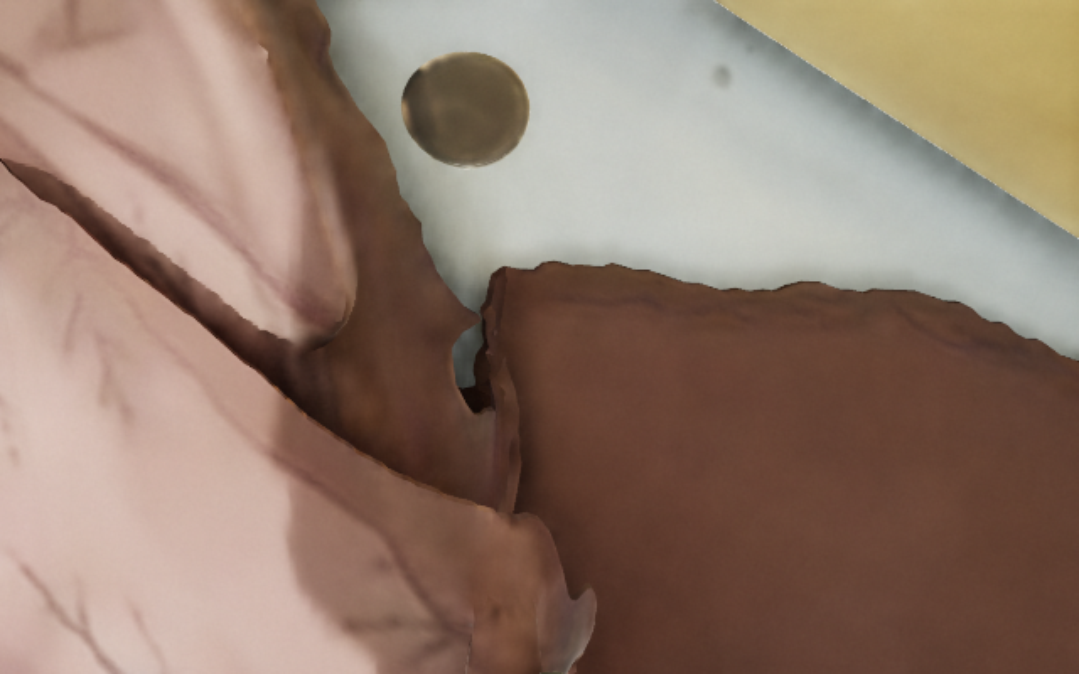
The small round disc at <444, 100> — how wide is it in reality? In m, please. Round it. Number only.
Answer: 0.03
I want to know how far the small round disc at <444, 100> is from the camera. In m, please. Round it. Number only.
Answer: 0.19
